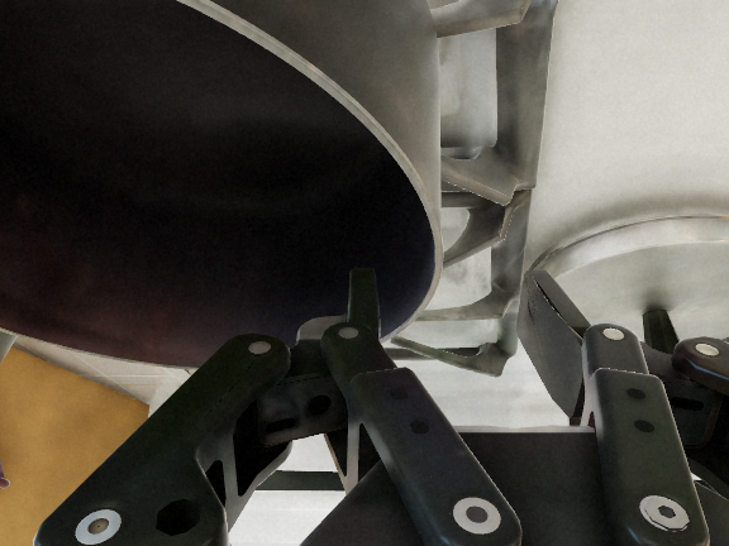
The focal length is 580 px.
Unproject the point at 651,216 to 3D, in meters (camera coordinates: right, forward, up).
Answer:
(0.147, 0.293, 0.029)

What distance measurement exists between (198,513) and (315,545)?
0.67 inches

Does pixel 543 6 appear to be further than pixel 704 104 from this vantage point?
No

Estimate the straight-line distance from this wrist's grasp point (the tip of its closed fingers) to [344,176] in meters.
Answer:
0.102

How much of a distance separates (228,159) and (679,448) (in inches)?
8.49

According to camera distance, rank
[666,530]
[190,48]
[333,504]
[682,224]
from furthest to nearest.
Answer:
[333,504], [682,224], [190,48], [666,530]

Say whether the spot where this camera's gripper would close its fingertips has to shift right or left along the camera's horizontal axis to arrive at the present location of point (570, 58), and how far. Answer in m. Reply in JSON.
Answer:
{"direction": "right", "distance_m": 0.058}

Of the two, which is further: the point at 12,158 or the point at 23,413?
the point at 23,413

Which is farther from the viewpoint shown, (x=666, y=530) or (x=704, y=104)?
(x=704, y=104)

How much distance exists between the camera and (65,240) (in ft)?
0.821

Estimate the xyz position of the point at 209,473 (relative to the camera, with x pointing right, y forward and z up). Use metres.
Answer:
(-0.027, 0.104, -0.035)

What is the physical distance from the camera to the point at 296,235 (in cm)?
26.8

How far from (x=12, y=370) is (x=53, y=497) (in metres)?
0.114

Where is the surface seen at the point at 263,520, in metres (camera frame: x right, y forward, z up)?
(-0.079, 0.467, -0.196)

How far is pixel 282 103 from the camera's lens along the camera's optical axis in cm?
22.6

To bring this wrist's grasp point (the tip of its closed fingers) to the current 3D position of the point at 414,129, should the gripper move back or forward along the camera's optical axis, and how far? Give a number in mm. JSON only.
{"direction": "back", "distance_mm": 40}

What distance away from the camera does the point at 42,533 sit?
0.250ft

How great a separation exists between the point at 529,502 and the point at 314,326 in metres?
0.068

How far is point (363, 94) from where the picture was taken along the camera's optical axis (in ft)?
0.380

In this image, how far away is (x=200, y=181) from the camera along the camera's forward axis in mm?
273

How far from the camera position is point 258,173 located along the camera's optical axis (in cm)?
26.4

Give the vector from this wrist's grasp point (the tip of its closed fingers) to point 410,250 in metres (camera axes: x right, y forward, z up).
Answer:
(-0.009, 0.027, 0.015)

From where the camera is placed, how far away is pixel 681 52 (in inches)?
8.72

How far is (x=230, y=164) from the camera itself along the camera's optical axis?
26.0cm

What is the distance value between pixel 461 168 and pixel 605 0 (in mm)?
88

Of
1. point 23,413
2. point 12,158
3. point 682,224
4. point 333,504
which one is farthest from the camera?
point 23,413

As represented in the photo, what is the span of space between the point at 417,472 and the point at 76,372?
1.813 feet
